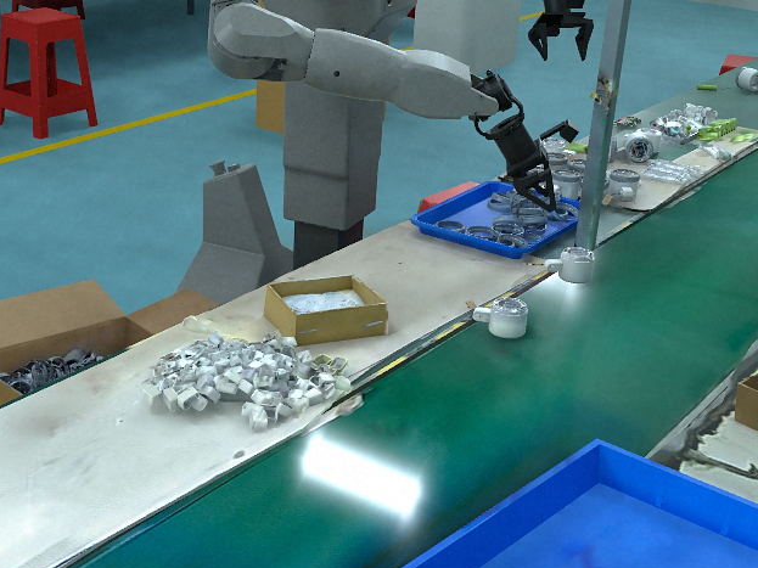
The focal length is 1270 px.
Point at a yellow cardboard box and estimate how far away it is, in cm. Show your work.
Location: (330, 326)
Opposite edges: (265, 317), (388, 302)
Span in the image = sqrt((388 - 265)^2 + (317 - 302)^2) = 124 px
Physical span ≈ 19.9 cm
Distance from the camera = focal length * physical span / span in the image = 1270 * 19.9 / 124 = 203.8 cm
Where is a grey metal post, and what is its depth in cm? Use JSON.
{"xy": [607, 85], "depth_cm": 221.3}
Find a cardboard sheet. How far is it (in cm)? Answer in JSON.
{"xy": [650, 198], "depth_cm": 261.1}
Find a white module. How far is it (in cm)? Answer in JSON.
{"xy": [574, 265], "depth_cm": 220.4}
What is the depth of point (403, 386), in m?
1.85
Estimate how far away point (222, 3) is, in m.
2.15
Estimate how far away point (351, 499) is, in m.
1.57
